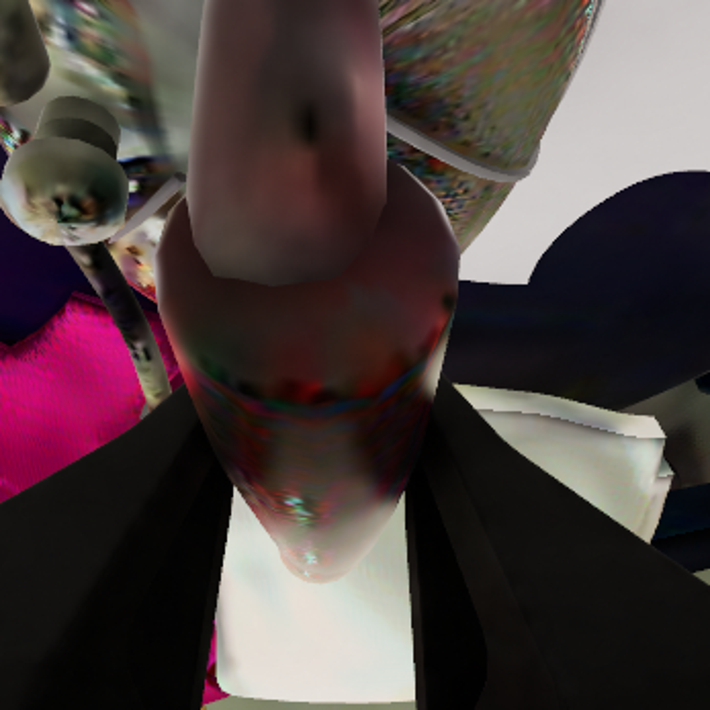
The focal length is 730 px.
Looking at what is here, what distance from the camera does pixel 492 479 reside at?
7.4 centimetres

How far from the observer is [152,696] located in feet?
0.293

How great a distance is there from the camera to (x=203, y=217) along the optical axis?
0.181 feet

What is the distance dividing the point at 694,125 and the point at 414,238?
22.7 centimetres

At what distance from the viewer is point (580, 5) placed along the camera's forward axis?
0.334 feet

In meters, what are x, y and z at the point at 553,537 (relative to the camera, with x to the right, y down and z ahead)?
(0.018, 0.017, 0.063)

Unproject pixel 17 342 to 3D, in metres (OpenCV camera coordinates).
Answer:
(-0.182, -0.002, 0.367)

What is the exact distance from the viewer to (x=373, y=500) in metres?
0.087

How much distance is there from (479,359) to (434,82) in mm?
330

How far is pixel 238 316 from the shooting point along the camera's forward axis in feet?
0.178

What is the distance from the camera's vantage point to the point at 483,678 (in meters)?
0.093

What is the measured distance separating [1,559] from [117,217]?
0.062 meters

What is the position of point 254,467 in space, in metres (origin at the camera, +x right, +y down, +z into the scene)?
(-0.010, 0.012, 0.073)

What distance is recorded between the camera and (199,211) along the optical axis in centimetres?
5.6

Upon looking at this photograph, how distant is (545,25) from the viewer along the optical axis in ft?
0.329
